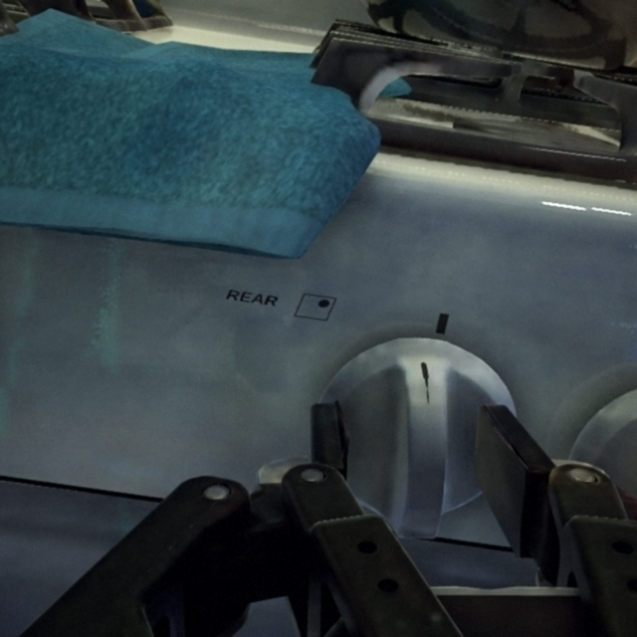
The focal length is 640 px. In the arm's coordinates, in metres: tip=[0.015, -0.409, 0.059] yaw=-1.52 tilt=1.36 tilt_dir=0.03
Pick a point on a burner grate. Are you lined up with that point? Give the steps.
Burner grate: at (371, 69)
Spot straight below the gripper: (384, 518)
Gap right in the image ≈ -0.014 m
Gap up in the image ≈ 0.109 m
Image right, in the arm's axes = (cos(yaw), sin(yaw)) = (cos(-1.52), sin(-1.52)) = (0.051, -0.999)
Image up, in the arm's axes = (-sin(yaw), cos(yaw)) = (0.999, 0.051)
Move = gap right × image right + gap up × image up = -0.014 × (0.051, -0.999) + 0.109 × (0.999, 0.051) = (0.108, 0.020) m
New position = tip + move = (0.015, -0.409) + (0.108, 0.020) = (0.123, -0.389) m
Length of the move = √(0.108² + 0.020²) = 0.110 m
Lined up (within 0.02 m)? 0.110 ≥ 0.02, so no
